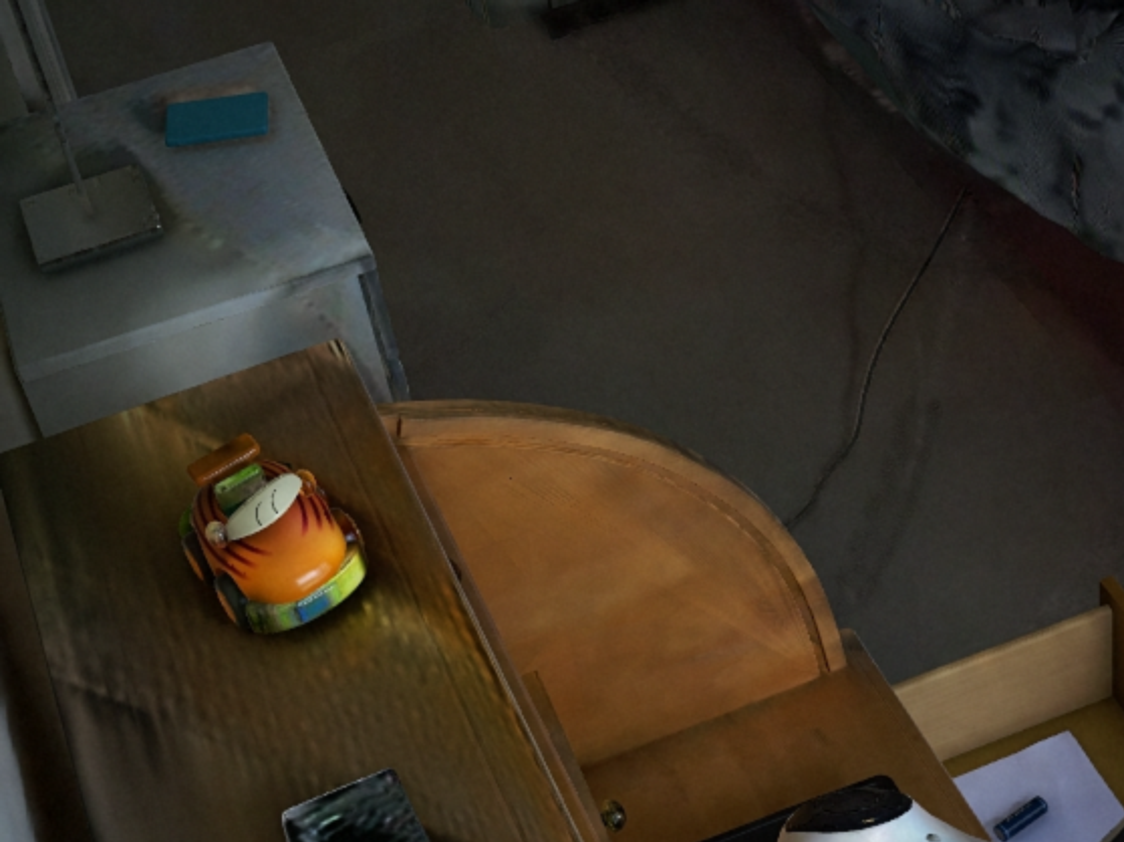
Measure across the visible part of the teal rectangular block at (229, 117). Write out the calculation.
Physical span: about 12.2 cm
Edge pixels: (165, 126), (267, 112)
Span in the image = sqrt((267 - 165)^2 + (126 - 112)^2) = 103 px
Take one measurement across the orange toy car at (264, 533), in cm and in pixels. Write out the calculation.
Physical span: about 8.7 cm
Edge pixels: (203, 581), (322, 489)
Span in the image = sqrt((322 - 203)^2 + (581 - 489)^2) = 150 px
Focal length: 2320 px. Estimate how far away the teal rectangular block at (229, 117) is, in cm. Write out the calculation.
Distance from the camera = focal length * physical span / span in the image = 2320 * 12.2 / 103 = 274.8 cm
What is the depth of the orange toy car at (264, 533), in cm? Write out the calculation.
Distance from the camera = focal length * physical span / span in the image = 2320 * 8.7 / 150 = 134.6 cm
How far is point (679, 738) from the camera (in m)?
1.79
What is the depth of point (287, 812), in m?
1.19
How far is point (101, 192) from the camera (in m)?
2.60
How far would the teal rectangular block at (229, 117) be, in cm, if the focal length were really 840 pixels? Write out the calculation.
Distance from the camera = focal length * physical span / span in the image = 840 * 12.2 / 103 = 99.5 cm
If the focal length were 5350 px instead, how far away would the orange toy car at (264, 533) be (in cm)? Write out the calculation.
Distance from the camera = focal length * physical span / span in the image = 5350 * 8.7 / 150 = 310.3 cm
